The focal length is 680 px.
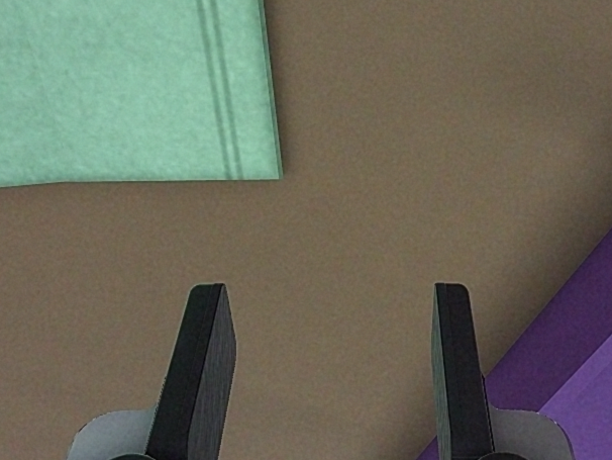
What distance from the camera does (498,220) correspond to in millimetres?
253

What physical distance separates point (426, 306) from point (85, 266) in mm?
139

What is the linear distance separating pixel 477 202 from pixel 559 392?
0.253ft

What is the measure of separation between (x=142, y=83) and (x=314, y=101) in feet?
0.184

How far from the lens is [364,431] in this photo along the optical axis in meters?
0.337

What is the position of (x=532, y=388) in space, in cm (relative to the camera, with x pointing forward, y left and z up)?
(26.6, -8.9, -6.2)

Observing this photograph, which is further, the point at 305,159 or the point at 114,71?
the point at 305,159

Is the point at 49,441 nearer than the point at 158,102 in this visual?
No

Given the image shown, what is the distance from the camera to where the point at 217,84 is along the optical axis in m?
0.222

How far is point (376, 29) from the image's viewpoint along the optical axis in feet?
0.693

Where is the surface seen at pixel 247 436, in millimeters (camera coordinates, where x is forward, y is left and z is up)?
(345, 28, -100)

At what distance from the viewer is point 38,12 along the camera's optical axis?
213 millimetres

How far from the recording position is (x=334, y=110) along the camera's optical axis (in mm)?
230

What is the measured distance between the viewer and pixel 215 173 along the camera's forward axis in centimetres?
24.4

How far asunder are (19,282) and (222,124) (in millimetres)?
121

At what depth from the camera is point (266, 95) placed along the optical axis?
22.3cm

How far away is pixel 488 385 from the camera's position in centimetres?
30.1

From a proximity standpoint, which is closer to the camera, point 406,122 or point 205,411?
point 205,411

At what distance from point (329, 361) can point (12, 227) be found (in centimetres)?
14.1

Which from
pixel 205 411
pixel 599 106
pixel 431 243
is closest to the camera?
pixel 205 411

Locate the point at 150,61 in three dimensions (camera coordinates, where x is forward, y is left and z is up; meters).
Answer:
(0.220, 0.049, 0.054)

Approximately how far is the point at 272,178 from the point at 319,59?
47 mm

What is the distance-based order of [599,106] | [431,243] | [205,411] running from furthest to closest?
[431,243] > [599,106] > [205,411]
